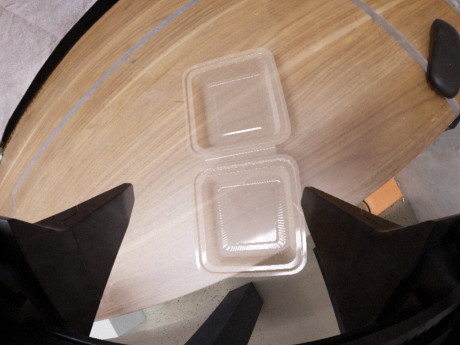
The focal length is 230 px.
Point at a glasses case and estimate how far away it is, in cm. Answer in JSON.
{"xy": [443, 73], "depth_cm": 17.8}
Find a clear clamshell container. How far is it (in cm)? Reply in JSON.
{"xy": [264, 185], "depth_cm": 30.2}
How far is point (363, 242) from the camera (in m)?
0.063
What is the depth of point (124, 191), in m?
0.098
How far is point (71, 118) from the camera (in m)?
0.494
